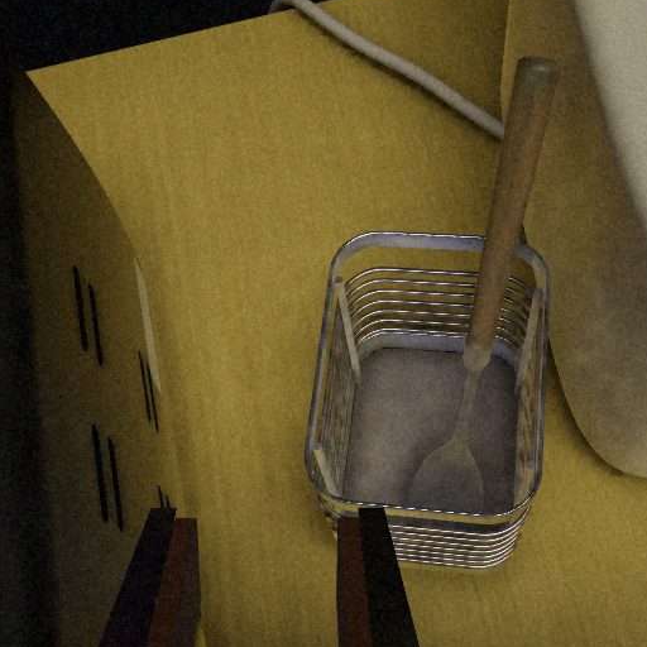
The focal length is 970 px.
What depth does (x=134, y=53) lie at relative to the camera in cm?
52.6

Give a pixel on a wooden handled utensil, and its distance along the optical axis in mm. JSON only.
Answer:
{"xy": [431, 485], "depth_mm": 378}

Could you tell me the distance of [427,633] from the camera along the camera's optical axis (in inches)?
15.01

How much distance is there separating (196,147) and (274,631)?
24.3cm

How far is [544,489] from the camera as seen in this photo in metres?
0.401

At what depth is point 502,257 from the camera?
325 millimetres

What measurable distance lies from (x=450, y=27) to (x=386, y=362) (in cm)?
19.4

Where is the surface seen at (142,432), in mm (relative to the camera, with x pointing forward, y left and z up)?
(319, 60, -36)

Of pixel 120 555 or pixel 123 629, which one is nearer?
pixel 123 629

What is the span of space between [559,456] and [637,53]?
0.179m

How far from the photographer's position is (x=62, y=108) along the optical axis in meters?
0.516

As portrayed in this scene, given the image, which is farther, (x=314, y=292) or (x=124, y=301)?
(x=314, y=292)

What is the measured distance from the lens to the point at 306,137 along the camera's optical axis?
0.491 metres

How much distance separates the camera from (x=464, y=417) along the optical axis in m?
0.357

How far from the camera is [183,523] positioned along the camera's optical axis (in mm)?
136

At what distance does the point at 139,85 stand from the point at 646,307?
1.056 ft

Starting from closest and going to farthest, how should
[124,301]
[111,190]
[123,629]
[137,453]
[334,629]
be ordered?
1. [123,629]
2. [137,453]
3. [124,301]
4. [334,629]
5. [111,190]

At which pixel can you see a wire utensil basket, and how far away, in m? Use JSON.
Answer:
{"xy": [408, 421], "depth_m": 0.410}

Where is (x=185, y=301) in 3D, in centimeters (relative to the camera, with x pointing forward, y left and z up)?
(45.8, 6.5, 1.0)
